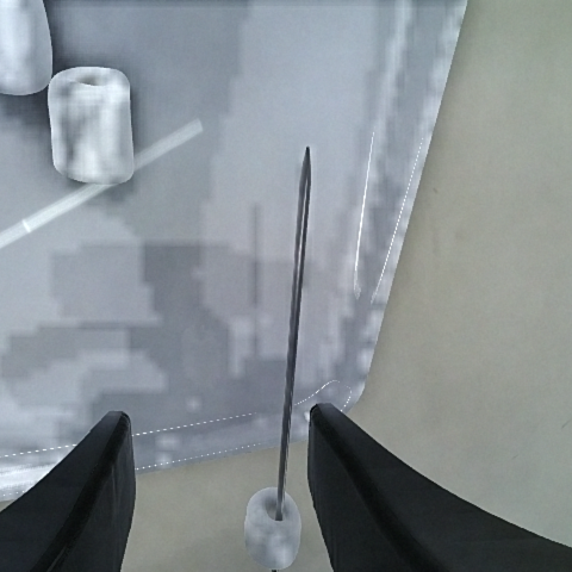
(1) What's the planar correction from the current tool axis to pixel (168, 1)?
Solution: Left by 1.2 centimetres, up by 10.2 centimetres.
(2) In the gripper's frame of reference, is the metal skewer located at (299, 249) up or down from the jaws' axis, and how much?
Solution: Up by 4.4 centimetres.
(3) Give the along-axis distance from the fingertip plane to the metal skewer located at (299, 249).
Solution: Approx. 1.0 centimetres.
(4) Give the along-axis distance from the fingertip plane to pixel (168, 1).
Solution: Approx. 4.2 centimetres.
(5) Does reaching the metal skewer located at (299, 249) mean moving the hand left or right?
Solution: Right.
